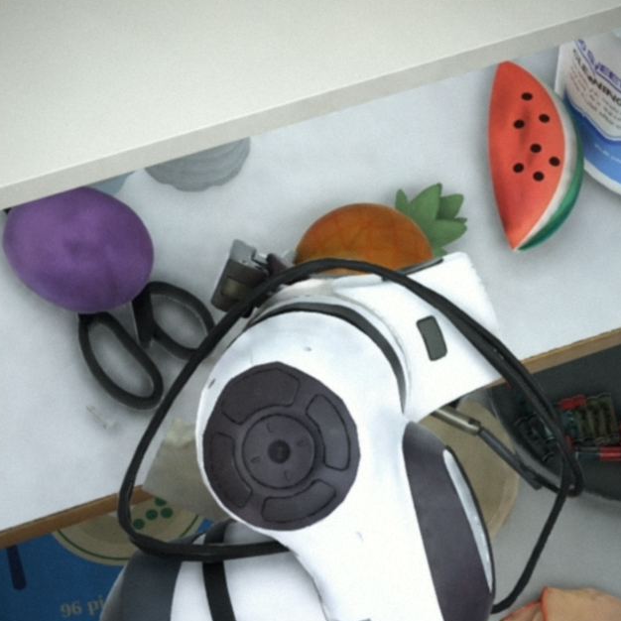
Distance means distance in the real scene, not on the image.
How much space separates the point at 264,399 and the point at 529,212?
40.8 cm

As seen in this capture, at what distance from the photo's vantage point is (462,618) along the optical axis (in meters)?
1.067

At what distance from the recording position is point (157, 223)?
4.662 feet

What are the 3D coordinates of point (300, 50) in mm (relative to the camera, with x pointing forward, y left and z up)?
(1100, 5, 119)

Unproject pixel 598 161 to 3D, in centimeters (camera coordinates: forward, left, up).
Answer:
(143.5, -17.2, 8.9)

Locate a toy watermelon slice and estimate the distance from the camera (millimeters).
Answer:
(528,204), 1391 millimeters

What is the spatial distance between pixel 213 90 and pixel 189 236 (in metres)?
0.338

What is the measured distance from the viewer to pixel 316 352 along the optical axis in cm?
103.5

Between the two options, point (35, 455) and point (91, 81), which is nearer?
point (91, 81)

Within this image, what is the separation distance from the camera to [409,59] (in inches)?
43.34

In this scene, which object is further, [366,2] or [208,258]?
[208,258]

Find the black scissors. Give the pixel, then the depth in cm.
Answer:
(143, 300), 138.1 cm

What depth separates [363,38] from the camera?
110.5 cm

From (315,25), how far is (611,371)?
3.052 feet

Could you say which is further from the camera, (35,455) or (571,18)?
(35,455)

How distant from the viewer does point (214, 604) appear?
1072mm

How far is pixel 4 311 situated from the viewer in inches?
54.47

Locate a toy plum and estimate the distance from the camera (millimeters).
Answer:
(72, 234), 1340 millimeters

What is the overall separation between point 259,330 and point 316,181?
38.4 cm

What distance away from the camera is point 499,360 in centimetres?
114.0
